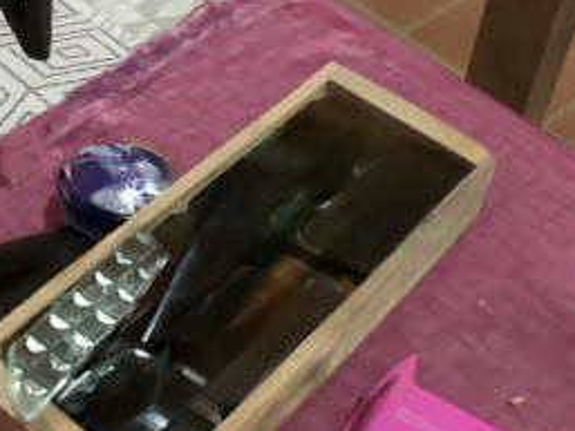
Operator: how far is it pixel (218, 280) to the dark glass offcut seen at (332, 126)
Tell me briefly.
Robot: Around 10.8 cm.
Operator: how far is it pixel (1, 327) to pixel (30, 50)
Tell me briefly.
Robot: Around 11.6 cm.
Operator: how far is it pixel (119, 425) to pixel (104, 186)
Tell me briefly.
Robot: Around 13.2 cm.
